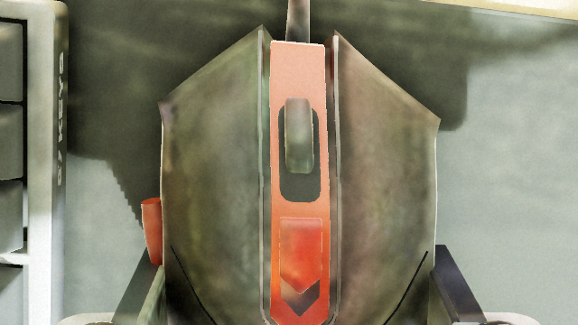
<question>Does point (219,226) lie farther from the camera than point (365,5)? Write 1 for yes and 0 for no.</question>
<answer>0</answer>
<question>Which is closer: point (216,239), point (72,114)?</question>
<answer>point (216,239)</answer>
<question>Does the black computer mouse at (272,158) lie beyond 7 centimetres of the camera? Write 1 for yes and 0 for no.</question>
<answer>1</answer>
<question>is point (245,49) closer than 7 centimetres to the camera
Write 1 for yes and 0 for no.</question>
<answer>0</answer>
<question>How far is point (143,292) from me, looking through this camera?</question>
<answer>about 13.3 centimetres</answer>
<question>What depth does the camera see point (12,109) at?</question>
<answer>about 14.9 centimetres</answer>
<question>Kindly provide the distance between the black computer mouse at (272,158) and point (365,5).</question>
<answer>about 5.4 centimetres</answer>
